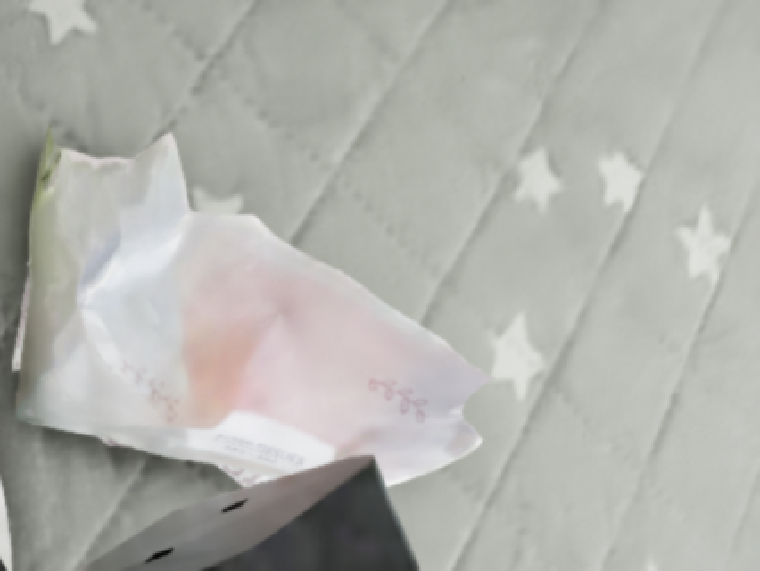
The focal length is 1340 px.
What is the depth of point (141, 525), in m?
0.352
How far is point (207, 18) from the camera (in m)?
0.400
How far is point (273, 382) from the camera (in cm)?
33.4
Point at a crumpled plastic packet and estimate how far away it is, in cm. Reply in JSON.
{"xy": [123, 250], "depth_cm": 31.1}
